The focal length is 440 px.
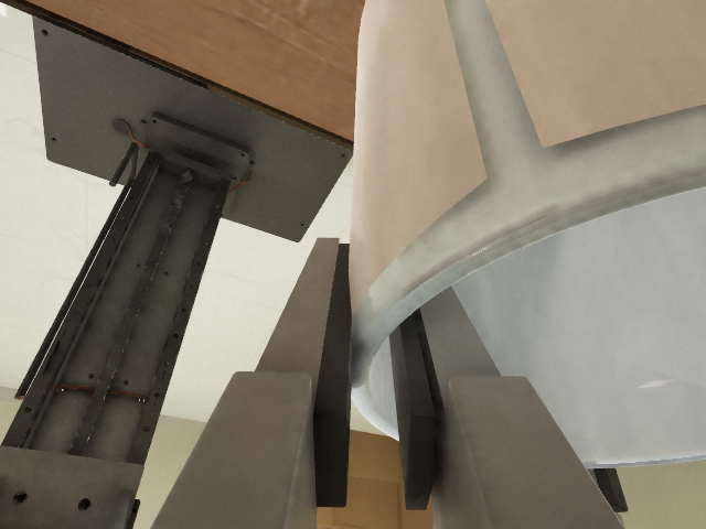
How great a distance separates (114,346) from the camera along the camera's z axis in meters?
0.542

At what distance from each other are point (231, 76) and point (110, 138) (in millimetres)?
566

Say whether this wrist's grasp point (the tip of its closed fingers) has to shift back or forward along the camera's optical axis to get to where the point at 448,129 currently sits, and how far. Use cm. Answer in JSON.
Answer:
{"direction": "back", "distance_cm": 3.7}

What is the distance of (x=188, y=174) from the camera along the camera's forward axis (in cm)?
73.8

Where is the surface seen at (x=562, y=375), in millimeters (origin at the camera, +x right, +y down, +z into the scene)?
(48, 26, 101)

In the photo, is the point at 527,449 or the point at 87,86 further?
the point at 87,86

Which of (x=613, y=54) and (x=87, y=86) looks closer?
(x=613, y=54)

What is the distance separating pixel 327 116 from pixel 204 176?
478mm

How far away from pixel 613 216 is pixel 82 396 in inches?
23.32

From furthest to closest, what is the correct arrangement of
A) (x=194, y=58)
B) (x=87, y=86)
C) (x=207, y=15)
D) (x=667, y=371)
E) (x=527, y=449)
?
(x=87, y=86)
(x=194, y=58)
(x=207, y=15)
(x=667, y=371)
(x=527, y=449)

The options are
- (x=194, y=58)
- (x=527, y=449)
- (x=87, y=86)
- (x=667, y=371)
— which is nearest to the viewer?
(x=527, y=449)

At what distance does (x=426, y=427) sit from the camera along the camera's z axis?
3.9 centimetres

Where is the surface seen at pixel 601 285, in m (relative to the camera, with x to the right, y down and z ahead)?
(0.062, 0.005, 0.109)

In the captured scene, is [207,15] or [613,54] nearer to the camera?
[613,54]

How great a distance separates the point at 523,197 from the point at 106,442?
1.971ft

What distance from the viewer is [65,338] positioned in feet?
1.695

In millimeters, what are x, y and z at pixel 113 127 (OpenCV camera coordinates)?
(-412, -236, 751)

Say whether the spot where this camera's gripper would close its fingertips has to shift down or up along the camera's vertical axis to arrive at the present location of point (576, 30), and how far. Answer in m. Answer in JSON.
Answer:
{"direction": "up", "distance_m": 0.024}

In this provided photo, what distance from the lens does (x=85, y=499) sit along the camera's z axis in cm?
43.1

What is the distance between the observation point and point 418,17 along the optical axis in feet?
0.213

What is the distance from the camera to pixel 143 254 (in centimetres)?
65.7

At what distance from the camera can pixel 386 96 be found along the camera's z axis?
6.6 cm

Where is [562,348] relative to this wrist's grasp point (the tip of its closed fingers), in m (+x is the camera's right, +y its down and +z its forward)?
(0.047, 0.019, 0.022)

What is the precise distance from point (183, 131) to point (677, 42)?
0.791 meters

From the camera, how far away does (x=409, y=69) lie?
6.0cm

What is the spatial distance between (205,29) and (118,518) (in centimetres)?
37.5

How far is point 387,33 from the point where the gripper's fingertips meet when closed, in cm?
4.2
